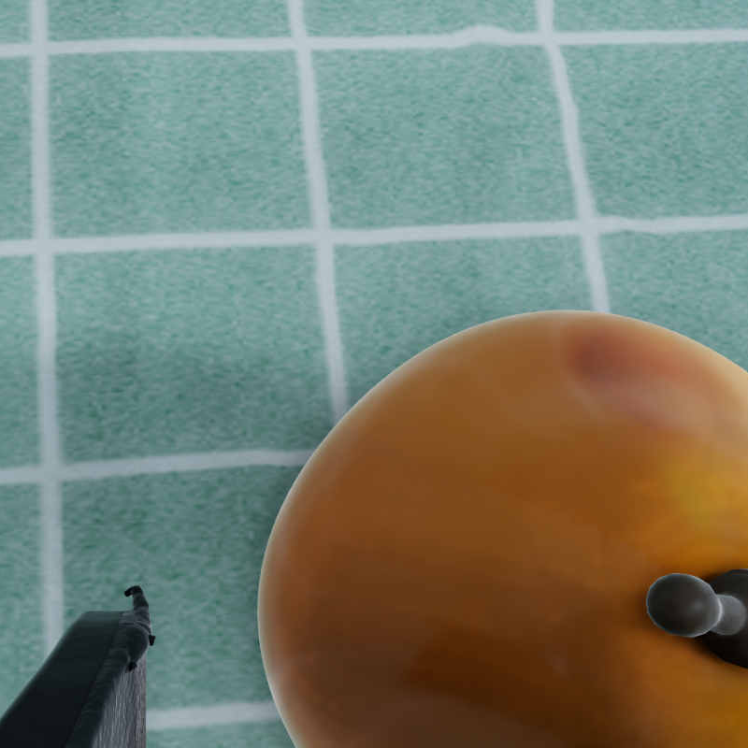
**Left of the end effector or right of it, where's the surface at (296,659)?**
left

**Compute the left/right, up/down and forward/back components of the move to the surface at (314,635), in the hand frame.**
left by 31 millimetres, up by 4 millimetres, forward by 6 millimetres

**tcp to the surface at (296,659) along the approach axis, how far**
8 millimetres

